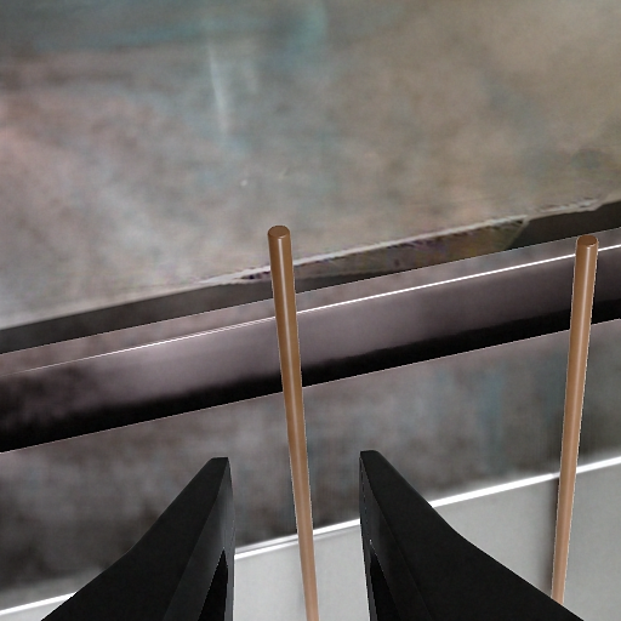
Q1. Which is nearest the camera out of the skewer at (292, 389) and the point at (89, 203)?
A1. That would be the skewer at (292, 389).

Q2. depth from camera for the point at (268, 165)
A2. Approximately 244 mm.

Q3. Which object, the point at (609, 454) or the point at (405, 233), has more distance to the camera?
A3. That would be the point at (405, 233).

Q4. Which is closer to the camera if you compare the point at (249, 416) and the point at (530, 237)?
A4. Pretty sure it's the point at (249, 416).

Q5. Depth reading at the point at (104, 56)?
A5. Its depth is about 334 mm.

